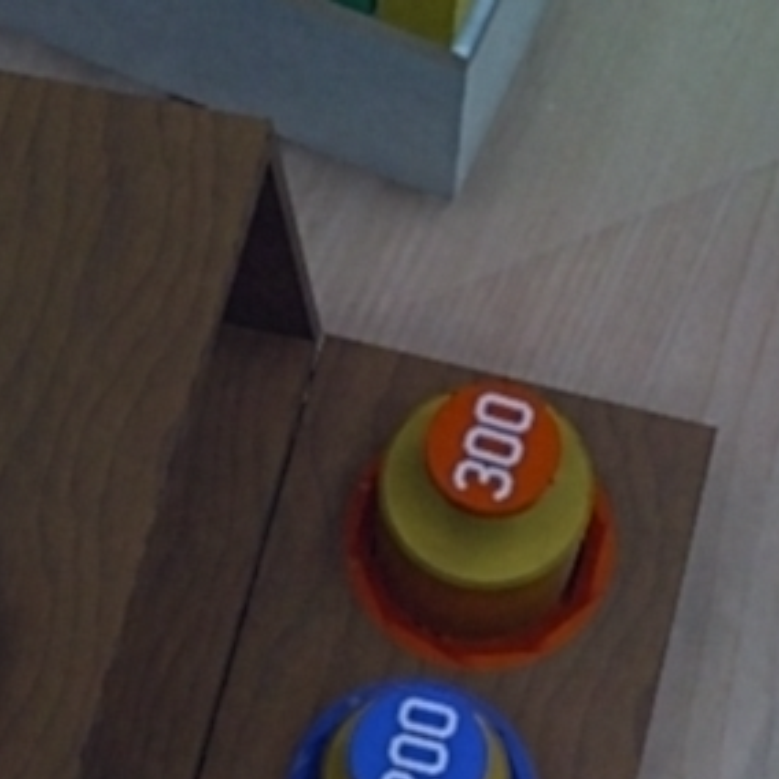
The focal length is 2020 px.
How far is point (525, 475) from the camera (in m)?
0.309
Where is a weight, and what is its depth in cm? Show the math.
Location: (473, 508)
Edge pixels: (378, 477), (578, 544)
Apparent size = sqrt((578 - 378)^2 + (544 - 477)^2) = 211 px
Actual size ≈ 3.4 cm
Depth = focal length * actual size / apparent size = 2020 * 3.4 / 211 = 32.5 cm
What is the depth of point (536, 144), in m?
0.400
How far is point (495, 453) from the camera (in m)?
0.310
